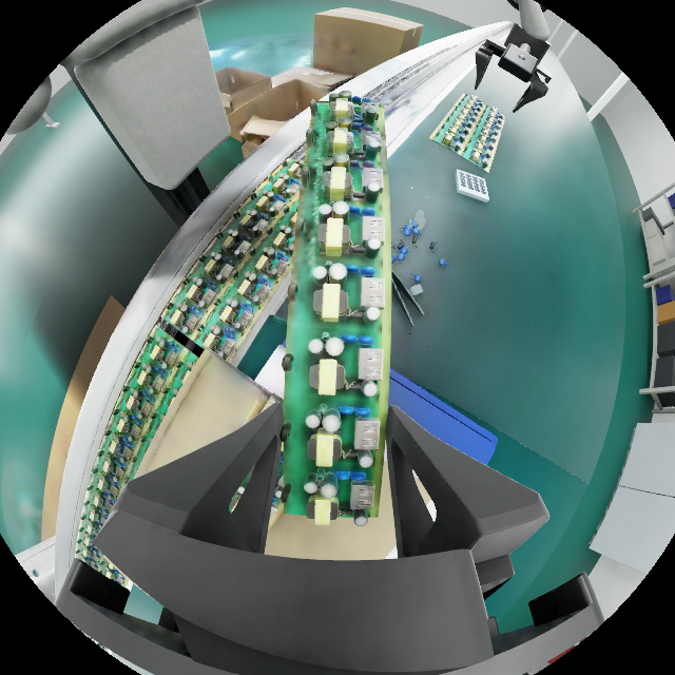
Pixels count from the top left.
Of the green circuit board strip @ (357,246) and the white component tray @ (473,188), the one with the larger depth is the white component tray.
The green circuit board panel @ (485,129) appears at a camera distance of 301 millimetres.
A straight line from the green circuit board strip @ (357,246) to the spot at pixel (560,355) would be 306 millimetres long.
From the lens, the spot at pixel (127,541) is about 28 millimetres away.
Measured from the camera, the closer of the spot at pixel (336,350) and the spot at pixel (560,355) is the spot at pixel (336,350).
